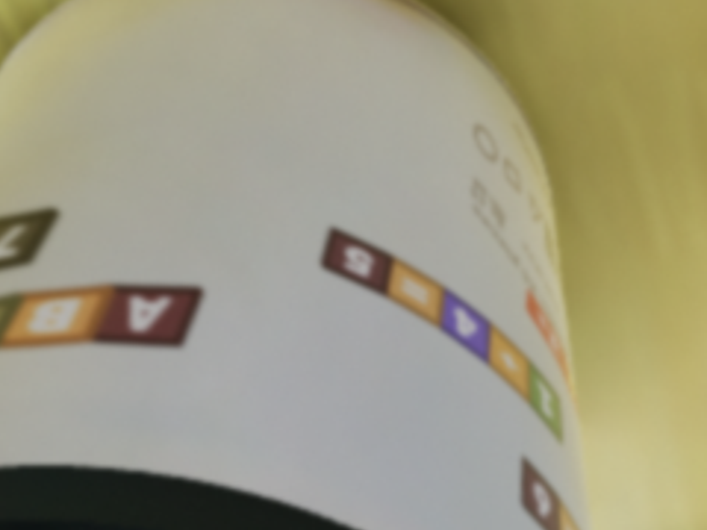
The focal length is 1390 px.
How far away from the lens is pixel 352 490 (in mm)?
228

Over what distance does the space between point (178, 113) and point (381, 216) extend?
54mm

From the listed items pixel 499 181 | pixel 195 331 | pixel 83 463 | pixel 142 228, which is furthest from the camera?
pixel 499 181

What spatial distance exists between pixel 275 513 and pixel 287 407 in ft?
0.075

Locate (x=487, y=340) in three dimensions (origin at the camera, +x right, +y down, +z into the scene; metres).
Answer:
(0.028, 0.015, 0.289)

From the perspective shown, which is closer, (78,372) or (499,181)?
(78,372)

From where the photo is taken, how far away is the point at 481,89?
383 millimetres

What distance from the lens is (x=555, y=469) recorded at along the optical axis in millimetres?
284

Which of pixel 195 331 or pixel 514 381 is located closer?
pixel 195 331

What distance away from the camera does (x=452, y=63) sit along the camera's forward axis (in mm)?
379

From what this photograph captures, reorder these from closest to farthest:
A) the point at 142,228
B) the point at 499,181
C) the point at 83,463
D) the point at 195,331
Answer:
the point at 83,463, the point at 195,331, the point at 142,228, the point at 499,181

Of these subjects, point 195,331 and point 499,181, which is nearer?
point 195,331

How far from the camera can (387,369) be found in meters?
0.257

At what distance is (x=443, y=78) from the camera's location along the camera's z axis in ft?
1.208

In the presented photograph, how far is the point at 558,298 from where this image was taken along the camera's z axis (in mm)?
358

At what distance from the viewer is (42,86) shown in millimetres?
347

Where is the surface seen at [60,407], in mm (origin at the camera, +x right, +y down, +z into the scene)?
(-48, 24, 230)

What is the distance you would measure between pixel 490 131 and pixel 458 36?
0.133ft

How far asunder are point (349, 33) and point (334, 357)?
0.131 m

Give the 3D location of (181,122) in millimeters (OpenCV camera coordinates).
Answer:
(-38, -32, 309)

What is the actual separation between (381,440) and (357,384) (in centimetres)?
1.3

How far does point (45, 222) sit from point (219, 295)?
0.047 meters

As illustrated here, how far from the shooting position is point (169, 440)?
0.224m
